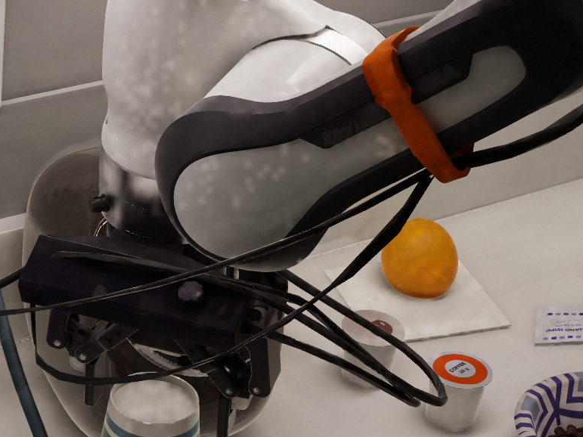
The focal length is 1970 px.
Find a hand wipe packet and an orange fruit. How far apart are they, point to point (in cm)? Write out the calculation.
Hand wipe packet: pixel (569, 327), depth ≈ 163.7 cm
Orange fruit: pixel (410, 271), depth ≈ 163.2 cm
Difference across the image ≈ 14.1 cm
Depth difference = 163.7 − 163.2 = 0.5 cm
Straight-line distance = √(difference across the image² + depth difference²) = √(14.1² + 0.5²) = 14.1 cm
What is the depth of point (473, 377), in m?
1.48
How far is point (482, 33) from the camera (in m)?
0.94
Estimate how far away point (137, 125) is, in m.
1.13
